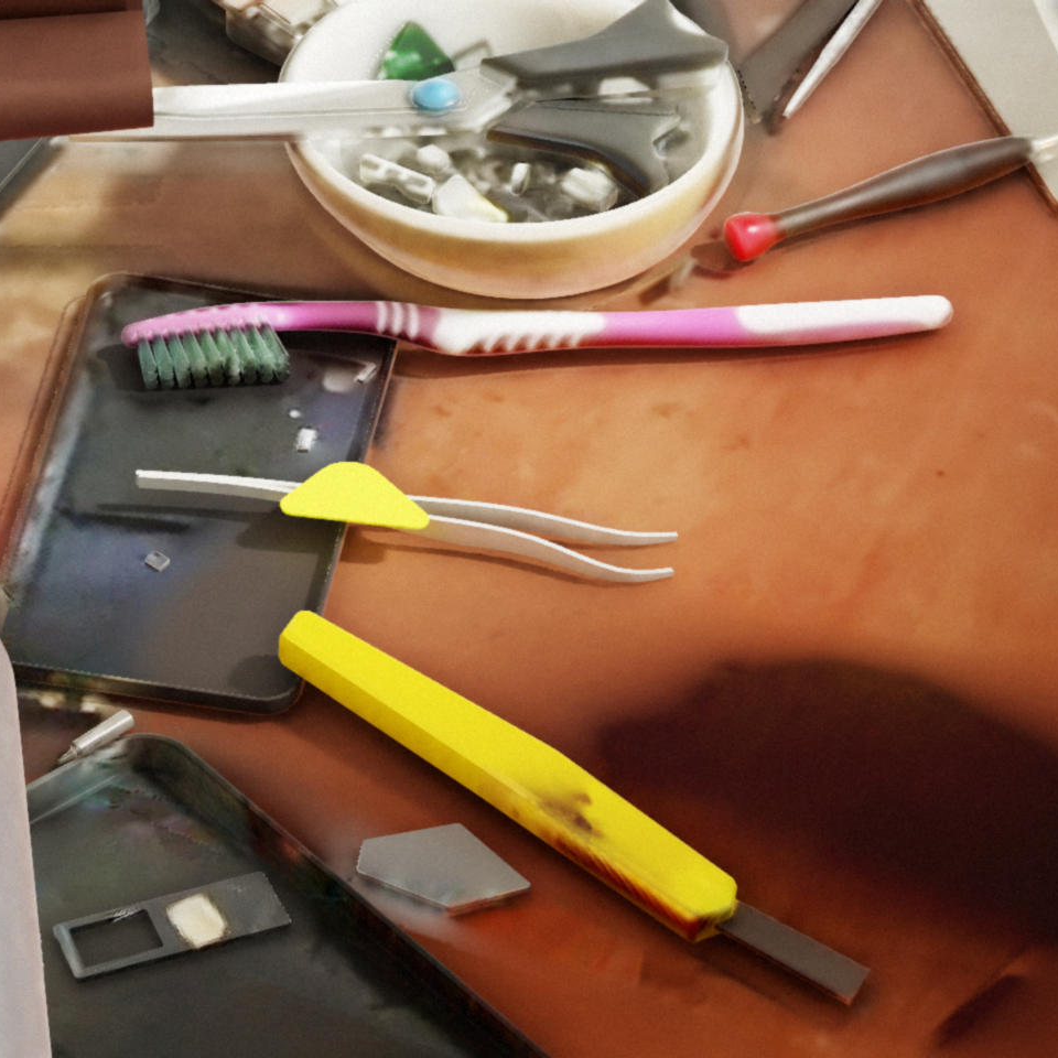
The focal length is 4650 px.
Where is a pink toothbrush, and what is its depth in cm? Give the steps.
Pixel: (872, 317)
Edges: (137, 350), (943, 296)
Span in the image = sqrt((943 - 137)^2 + (350 - 296)^2) = 808 px
True span ≈ 18.6 cm
Distance from the camera = focal length * true span / span in the image = 4650 * 18.6 / 808 = 107.0 cm
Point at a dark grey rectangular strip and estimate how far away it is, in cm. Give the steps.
Pixel: (186, 934)
Edges: (63, 955), (278, 898)
Span in the image = sqrt((278 - 63)^2 + (955 - 898)^2) = 222 px
True span ≈ 4.5 cm
Distance from the camera = focal length * true span / span in the image = 4650 * 4.5 / 222 = 94.3 cm
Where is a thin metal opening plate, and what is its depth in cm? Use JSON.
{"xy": [459, 873], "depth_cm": 93.4}
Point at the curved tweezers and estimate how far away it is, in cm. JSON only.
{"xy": [474, 528], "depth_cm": 100.7}
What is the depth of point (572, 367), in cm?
106.3
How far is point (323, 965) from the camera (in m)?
0.913
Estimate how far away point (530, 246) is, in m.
1.048
